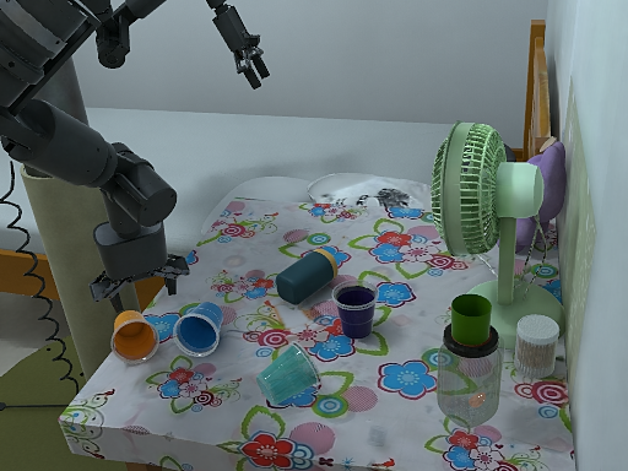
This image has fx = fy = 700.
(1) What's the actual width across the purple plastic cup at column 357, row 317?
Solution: ~62 millimeters.
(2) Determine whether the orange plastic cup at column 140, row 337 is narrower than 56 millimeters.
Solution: No.
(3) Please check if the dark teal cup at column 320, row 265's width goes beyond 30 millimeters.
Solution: Yes.
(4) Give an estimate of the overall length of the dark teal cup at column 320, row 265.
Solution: ~122 millimeters.
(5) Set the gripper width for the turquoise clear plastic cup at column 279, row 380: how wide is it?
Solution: ~61 millimeters.
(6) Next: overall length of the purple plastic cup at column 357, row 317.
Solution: ~101 millimeters.
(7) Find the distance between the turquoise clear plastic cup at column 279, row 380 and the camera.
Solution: ~1034 millimeters.
